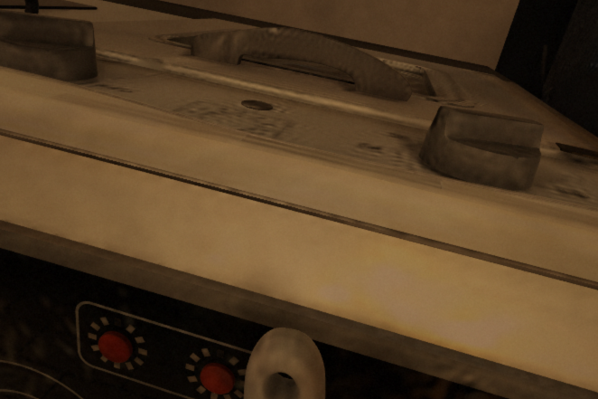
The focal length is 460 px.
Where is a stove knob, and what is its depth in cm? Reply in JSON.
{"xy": [497, 161], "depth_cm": 15.4}
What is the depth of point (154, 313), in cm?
15.0
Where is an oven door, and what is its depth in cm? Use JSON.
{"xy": [260, 55], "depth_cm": 26.2}
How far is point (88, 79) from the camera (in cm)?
19.6
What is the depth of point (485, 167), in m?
0.156
